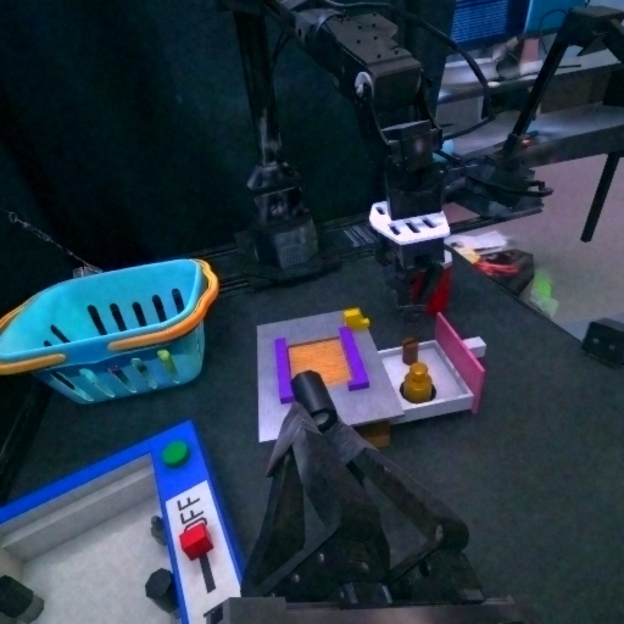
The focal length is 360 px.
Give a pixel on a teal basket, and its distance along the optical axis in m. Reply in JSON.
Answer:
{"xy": [27, 330], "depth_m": 0.484}

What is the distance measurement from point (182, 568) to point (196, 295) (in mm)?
297

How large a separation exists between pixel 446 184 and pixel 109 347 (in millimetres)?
400

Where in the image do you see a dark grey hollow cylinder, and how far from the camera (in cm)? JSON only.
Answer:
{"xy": [321, 405], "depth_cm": 18.5}

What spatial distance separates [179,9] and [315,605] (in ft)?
2.839

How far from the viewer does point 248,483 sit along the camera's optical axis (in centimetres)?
38.9

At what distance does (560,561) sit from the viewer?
0.984ft

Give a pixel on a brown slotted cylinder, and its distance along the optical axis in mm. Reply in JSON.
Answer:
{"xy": [408, 355], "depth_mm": 439}

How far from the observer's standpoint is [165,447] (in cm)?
35.2

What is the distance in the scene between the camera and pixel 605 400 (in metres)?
0.417

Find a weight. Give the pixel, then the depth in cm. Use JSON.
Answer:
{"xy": [416, 393], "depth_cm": 39.8}

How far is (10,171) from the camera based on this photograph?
2.108ft

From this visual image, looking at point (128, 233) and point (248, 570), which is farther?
point (128, 233)

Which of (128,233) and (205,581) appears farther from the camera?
(128,233)

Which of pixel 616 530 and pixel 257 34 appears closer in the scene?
pixel 616 530

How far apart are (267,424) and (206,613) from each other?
13.5cm

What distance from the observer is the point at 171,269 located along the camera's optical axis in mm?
561

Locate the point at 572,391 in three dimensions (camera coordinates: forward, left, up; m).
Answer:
(0.432, -0.309, -0.095)

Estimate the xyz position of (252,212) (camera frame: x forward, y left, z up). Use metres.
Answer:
(0.850, 0.138, 0.232)

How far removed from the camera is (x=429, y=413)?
1.295ft

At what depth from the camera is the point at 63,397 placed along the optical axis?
532 millimetres
